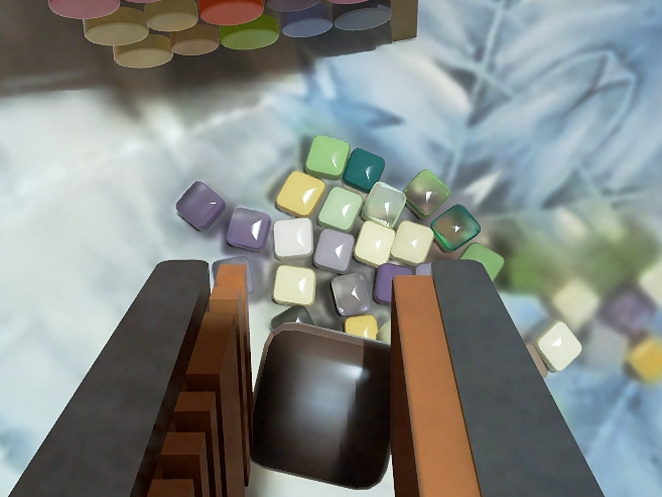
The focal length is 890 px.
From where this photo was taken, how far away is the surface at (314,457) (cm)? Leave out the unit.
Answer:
7.1
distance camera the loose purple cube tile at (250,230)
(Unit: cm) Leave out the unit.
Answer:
25.2
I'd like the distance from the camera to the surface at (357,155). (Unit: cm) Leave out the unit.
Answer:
25.4
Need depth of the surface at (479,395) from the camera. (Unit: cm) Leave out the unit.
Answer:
5.1
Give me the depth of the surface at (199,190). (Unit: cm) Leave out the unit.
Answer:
25.4
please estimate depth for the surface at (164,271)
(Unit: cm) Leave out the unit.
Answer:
6.8
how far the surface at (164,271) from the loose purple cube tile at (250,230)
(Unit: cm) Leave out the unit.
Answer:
18.5
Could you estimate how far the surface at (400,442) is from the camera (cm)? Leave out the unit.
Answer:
5.8
